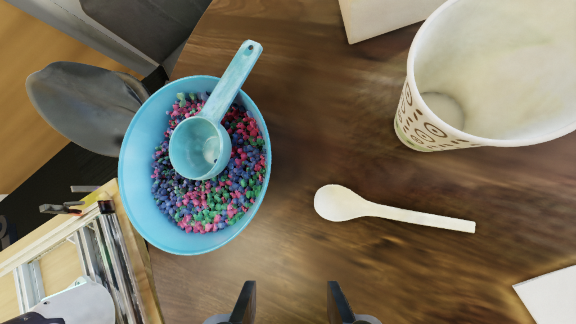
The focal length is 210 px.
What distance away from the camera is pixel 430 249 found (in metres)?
0.20

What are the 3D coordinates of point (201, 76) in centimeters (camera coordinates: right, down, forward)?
(-8.6, -8.5, 21.2)

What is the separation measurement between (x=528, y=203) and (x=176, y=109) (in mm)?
351

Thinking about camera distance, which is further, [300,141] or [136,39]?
[136,39]

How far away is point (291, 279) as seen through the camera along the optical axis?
23.3 centimetres

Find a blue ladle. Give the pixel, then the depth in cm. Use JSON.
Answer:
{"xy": [206, 139], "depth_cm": 23.3}

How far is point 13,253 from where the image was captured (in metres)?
0.68

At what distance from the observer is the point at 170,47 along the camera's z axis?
1125 millimetres

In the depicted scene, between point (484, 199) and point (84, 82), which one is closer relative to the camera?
point (484, 199)

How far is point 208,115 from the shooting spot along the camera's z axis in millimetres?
199

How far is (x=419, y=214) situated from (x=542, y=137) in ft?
0.38

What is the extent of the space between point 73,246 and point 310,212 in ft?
2.53

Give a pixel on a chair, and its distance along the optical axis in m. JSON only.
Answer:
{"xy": [102, 120], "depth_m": 1.049}

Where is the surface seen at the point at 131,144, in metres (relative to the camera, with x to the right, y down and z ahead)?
(-0.173, -0.020, 0.236)

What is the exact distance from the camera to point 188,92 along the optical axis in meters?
0.23

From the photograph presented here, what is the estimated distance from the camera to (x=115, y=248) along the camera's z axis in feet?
1.78

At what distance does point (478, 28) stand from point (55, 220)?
1004 millimetres

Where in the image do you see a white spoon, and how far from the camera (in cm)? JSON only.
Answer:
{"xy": [329, 202], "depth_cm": 22.7}

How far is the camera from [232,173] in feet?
0.71

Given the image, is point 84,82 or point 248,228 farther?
point 84,82
